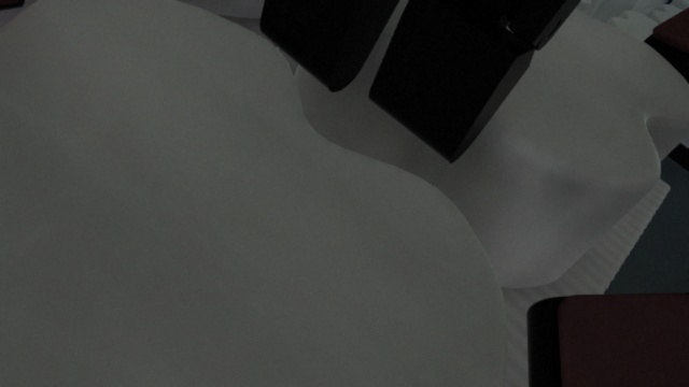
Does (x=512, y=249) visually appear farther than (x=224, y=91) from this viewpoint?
Yes

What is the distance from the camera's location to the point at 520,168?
0.449 feet

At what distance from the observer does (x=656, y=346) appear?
0.264ft

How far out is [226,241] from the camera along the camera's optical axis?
86 mm

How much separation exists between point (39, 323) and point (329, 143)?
61 millimetres

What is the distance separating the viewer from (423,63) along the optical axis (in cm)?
11.8

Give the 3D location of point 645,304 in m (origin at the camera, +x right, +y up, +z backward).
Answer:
(0.047, -0.017, -0.084)

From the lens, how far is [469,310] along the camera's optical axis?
9.2 cm

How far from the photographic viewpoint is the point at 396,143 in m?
0.173

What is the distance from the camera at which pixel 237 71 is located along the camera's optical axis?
0.115 metres

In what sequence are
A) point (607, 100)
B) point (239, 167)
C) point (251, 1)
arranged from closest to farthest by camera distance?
point (239, 167) → point (607, 100) → point (251, 1)

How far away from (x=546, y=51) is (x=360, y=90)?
2.50 inches

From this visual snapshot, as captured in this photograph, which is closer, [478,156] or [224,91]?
[224,91]

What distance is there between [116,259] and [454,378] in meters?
0.053

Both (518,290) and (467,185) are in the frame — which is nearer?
(467,185)

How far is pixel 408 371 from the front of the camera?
0.081 meters

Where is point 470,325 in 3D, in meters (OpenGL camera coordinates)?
(0.021, -0.022, -0.090)

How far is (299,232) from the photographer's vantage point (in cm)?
9.2

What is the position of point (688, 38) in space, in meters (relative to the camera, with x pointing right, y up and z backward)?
(0.130, 0.059, -0.205)

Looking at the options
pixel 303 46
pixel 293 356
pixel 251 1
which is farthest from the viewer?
pixel 251 1

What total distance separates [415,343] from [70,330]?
4.9 cm
